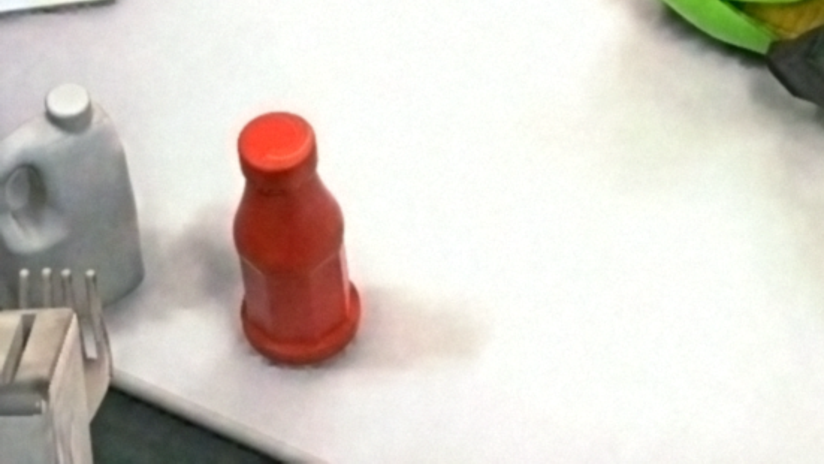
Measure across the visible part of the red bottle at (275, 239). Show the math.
Real size ≈ 2.8 cm
Edges: (235, 243), (343, 233)
Size in pixels = √((343 - 235)² + (243 - 233)²) = 108 px
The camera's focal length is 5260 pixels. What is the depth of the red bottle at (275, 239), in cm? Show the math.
Depth = focal length × real size / size in pixels = 5260 × 2.8 / 108 = 136.4 cm
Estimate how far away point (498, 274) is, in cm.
139.7
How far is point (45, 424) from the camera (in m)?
1.21
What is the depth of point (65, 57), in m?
1.45
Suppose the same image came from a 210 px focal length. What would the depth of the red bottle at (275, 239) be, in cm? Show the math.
Depth = focal length × real size / size in pixels = 210 × 2.8 / 108 = 5.4 cm
